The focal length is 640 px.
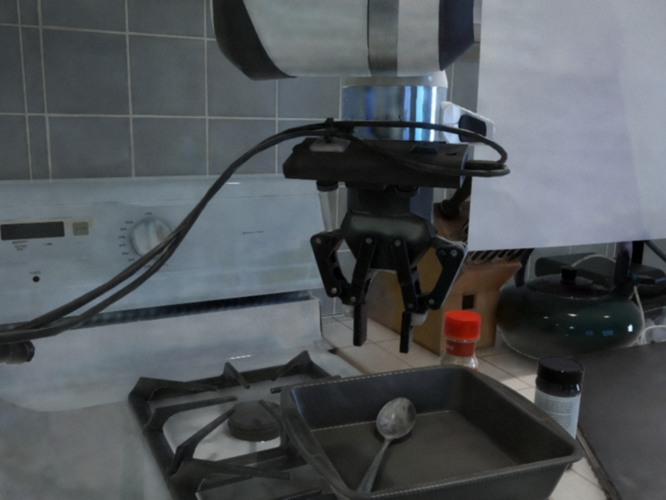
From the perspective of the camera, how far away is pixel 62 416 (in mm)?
763

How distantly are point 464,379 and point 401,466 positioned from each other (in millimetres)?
150

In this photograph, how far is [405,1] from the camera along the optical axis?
0.402 m

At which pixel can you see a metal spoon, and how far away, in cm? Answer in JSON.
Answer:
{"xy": [390, 426], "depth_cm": 67.4}

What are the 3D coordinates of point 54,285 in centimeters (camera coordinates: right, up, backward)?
(-33.9, -4.3, -77.4)

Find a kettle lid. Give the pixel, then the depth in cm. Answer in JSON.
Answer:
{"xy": [558, 284], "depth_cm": 95.5}

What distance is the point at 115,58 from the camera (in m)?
0.875

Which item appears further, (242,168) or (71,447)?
(242,168)

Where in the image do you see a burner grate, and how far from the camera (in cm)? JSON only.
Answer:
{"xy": [201, 476], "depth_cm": 61.1}

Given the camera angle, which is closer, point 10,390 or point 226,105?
point 10,390

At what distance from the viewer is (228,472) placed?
60.3 cm

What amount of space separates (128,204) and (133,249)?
5.9cm

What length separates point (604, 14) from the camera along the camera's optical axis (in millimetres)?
813

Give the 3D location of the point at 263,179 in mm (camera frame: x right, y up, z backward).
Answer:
(-100, 101, -919)

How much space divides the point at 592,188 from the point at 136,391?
64.7cm

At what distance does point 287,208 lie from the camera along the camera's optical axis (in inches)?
36.51

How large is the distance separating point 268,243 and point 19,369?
14.35 inches

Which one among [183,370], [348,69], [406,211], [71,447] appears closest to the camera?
[348,69]

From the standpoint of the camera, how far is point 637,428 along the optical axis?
683 mm

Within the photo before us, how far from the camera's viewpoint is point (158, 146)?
925 millimetres
